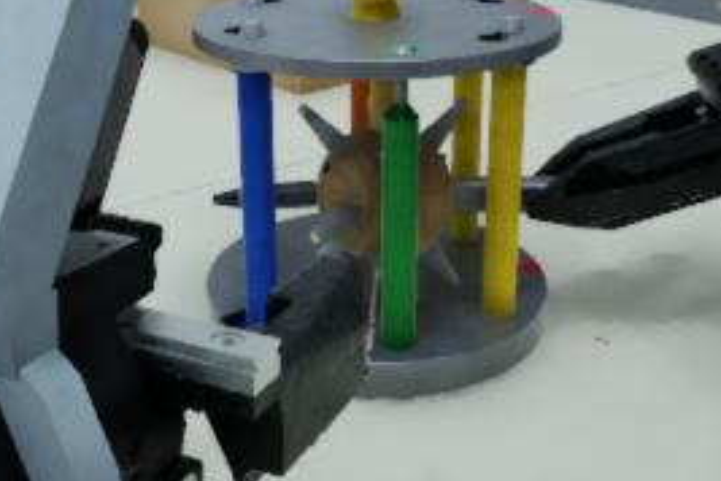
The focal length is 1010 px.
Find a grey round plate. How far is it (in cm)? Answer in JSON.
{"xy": [355, 47], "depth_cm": 32.4}
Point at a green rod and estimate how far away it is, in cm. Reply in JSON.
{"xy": [403, 158], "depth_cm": 32.5}
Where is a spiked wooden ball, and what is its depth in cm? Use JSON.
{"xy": [365, 144], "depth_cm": 36.4}
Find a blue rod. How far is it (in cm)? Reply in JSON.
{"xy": [260, 244], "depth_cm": 35.8}
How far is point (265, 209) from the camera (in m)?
0.354
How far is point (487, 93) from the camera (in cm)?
69.9
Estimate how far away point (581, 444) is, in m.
0.319
